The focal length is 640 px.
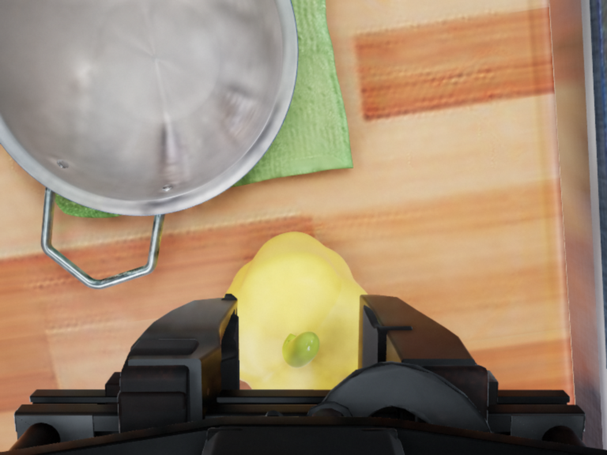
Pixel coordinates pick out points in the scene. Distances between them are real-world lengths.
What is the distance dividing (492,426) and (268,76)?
13.1 centimetres

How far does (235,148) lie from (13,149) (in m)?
0.066

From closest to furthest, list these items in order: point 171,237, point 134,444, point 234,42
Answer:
1. point 134,444
2. point 234,42
3. point 171,237

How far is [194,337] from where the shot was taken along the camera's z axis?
122 millimetres

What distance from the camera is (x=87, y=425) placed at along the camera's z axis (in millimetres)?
111

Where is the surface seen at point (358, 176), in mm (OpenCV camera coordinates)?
(20, -18, 229)

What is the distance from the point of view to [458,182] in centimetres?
23.0

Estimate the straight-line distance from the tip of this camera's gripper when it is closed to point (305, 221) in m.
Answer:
0.081

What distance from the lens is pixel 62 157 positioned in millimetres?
203

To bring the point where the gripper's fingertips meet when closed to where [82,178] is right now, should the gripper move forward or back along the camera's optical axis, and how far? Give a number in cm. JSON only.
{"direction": "forward", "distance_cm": 4.3}

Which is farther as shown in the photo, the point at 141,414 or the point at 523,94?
the point at 523,94

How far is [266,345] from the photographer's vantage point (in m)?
0.185

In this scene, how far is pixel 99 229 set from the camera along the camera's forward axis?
9.19 inches

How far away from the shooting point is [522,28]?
220 mm

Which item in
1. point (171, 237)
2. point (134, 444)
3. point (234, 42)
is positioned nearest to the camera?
point (134, 444)

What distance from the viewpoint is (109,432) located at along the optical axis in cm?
11.5

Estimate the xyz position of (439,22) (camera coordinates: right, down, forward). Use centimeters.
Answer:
(4.7, -7.0, 21.9)

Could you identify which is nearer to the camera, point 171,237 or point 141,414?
point 141,414

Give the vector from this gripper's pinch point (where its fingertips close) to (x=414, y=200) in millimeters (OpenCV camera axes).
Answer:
(41, -38, 73)

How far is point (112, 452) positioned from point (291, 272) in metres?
0.097

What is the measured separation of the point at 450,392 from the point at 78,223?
17.1 cm

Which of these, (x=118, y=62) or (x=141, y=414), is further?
(x=118, y=62)

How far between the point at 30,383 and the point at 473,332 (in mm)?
169

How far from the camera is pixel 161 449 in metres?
0.093

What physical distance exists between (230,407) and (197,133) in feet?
0.408

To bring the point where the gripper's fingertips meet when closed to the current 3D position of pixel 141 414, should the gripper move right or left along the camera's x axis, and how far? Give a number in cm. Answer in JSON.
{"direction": "left", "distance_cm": 2.6}

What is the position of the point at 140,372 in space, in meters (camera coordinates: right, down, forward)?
(-0.027, 0.024, 0.107)
